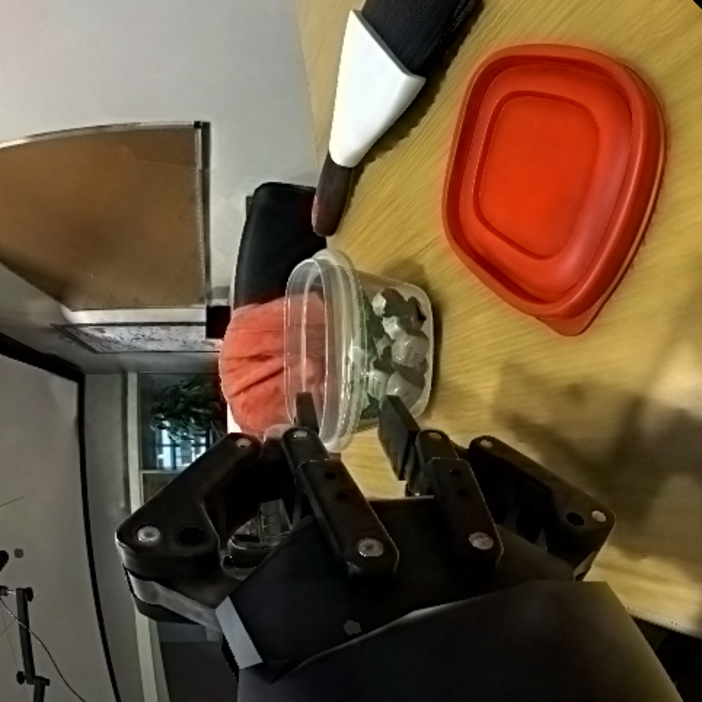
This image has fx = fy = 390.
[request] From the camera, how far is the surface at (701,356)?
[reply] It's roughly 3.4 in from the lens.
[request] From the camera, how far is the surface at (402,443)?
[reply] It's roughly 5.6 in from the lens.
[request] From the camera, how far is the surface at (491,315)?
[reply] It's roughly 7.2 in from the lens.
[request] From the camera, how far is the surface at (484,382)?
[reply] It's roughly 7.5 in from the lens.
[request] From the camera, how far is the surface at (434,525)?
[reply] It's roughly 3.5 in from the lens.
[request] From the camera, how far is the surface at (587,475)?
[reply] It's roughly 4.9 in from the lens.
